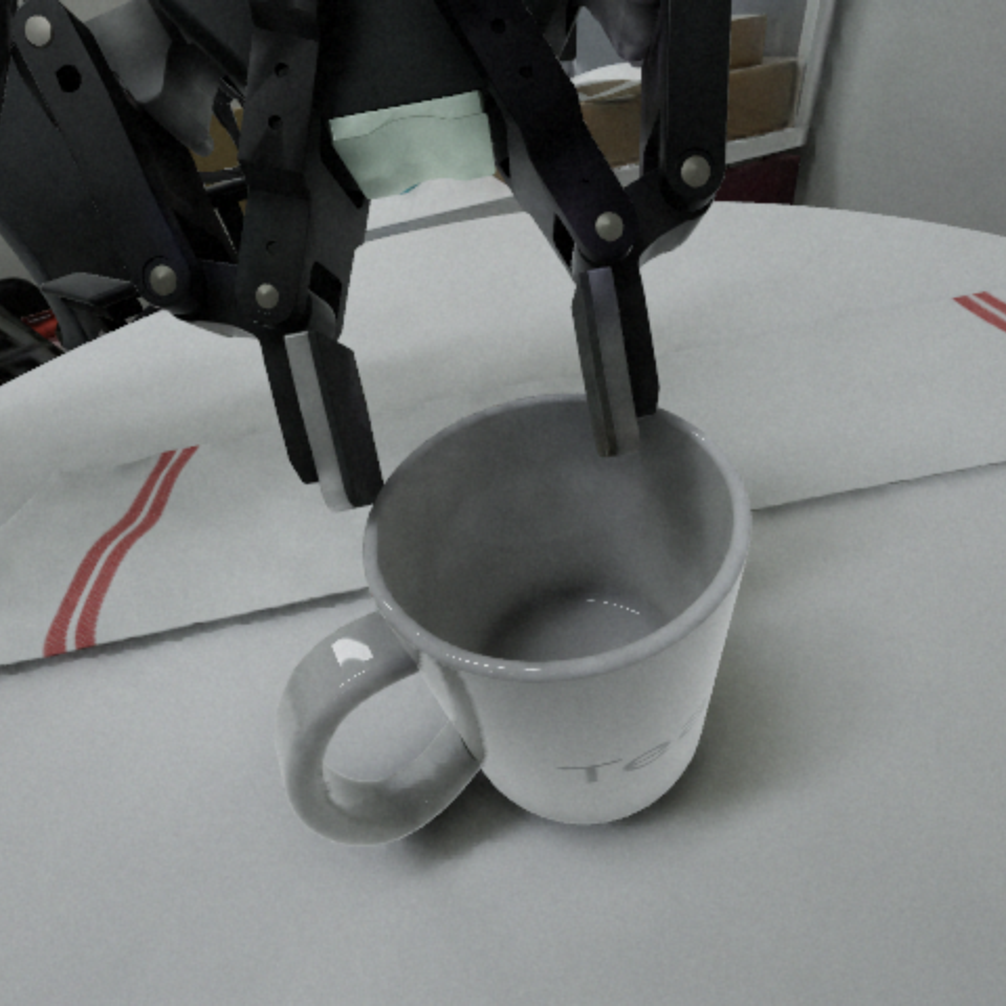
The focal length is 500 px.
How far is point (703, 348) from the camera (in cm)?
31.8
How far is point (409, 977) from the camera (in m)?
0.128
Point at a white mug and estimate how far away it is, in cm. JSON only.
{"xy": [514, 631], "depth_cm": 18.7}
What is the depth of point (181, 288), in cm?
9.6
